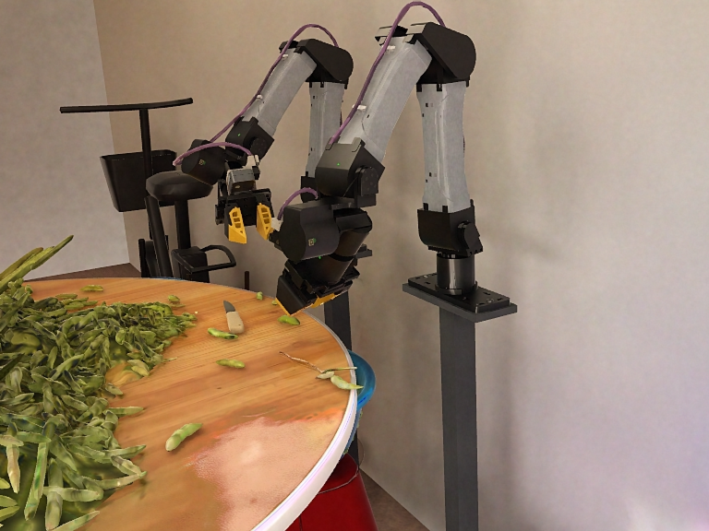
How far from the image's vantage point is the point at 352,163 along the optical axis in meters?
1.005

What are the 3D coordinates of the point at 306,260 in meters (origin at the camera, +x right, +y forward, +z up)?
(-0.069, 1.101, 0.007)

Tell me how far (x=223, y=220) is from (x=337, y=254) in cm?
40.8

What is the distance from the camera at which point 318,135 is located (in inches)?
61.53

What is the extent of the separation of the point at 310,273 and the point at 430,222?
224 millimetres

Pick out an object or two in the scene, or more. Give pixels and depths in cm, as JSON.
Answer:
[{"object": "green pod", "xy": [173, 442], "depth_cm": 81.6}, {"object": "beige handled knife", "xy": [232, 317], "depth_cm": 120.2}]

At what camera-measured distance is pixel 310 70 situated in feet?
4.949

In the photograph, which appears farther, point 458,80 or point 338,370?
point 458,80

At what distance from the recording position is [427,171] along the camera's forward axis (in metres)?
1.179

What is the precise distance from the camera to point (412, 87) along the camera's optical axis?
3.535 feet

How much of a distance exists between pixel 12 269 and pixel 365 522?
807 millimetres

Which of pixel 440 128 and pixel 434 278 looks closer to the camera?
pixel 440 128

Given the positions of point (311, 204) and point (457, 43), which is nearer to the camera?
point (311, 204)

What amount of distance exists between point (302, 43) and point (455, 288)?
1.953ft

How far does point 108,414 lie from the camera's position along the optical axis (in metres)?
0.882

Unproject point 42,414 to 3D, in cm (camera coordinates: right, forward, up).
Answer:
(-34.3, 83.8, -16.4)

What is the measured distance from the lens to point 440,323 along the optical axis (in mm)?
1277

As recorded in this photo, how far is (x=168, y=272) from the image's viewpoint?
3.051 metres
